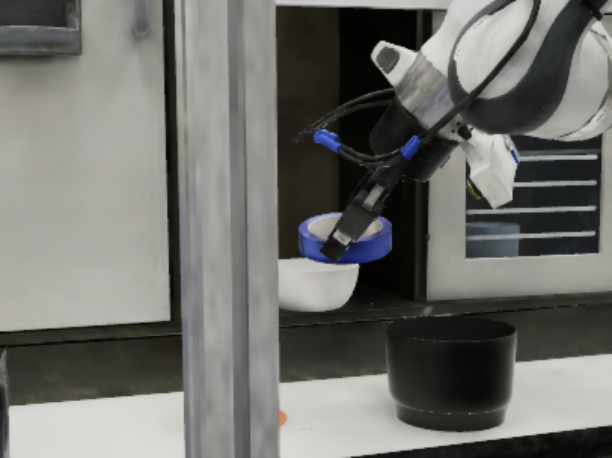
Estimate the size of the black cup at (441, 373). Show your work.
True span ≈ 11.8 cm
Edge pixels: (387, 373), (514, 373)
Apparent span = 514 − 387 = 127 px
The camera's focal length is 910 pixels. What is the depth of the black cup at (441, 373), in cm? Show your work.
Depth = focal length × true span ÷ apparent span = 910 × 11.8 ÷ 127 = 84.6 cm
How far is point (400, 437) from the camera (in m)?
0.836
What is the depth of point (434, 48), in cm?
82.0
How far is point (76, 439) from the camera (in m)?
0.848
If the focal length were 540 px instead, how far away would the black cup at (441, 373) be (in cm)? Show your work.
Depth = focal length × true span ÷ apparent span = 540 × 11.8 ÷ 127 = 50.2 cm
